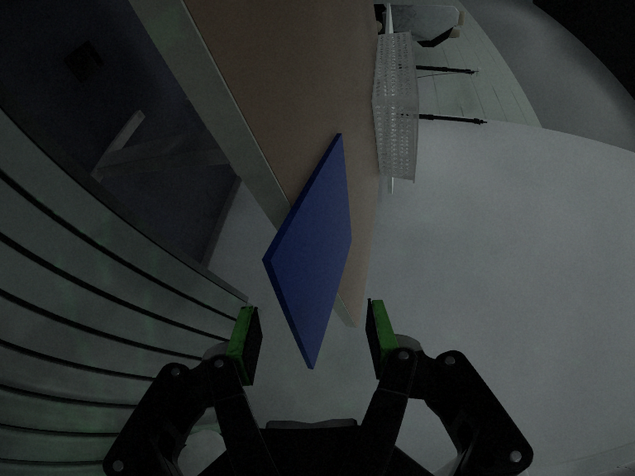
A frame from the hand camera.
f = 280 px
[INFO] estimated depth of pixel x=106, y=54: 625 millimetres.
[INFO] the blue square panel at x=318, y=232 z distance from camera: 167 millimetres.
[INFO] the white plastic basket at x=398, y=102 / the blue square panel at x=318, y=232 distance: 308 millimetres.
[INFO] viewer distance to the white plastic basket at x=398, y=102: 369 millimetres.
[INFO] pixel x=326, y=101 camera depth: 175 millimetres.
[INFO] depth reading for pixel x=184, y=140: 565 millimetres.
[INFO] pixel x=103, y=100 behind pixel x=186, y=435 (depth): 595 millimetres.
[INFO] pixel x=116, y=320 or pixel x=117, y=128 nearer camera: Pixel x=116, y=320.
